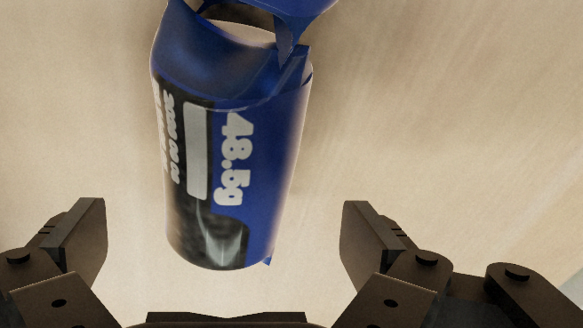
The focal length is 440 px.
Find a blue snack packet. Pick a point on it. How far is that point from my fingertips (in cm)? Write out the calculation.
Where the fingertips would meet: pixel (225, 220), depth ≈ 15.2 cm
Blue snack packet: pixel (208, 221), depth ≈ 14.2 cm
Forward = object depth - fingertip depth = 14.2 - 15.2 = -1.0 cm
Right of the fingertips ≈ -0.5 cm
Down from the fingertips ≈ -0.1 cm
Straight-line distance = sqrt(forward^2 + right^2 + down^2) = sqrt((-1.0)^2 + (-0.5)^2 + (-0.1)^2) = 1.1 cm
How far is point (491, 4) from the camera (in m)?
0.139
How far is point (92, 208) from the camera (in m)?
0.132
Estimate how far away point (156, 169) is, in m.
0.188
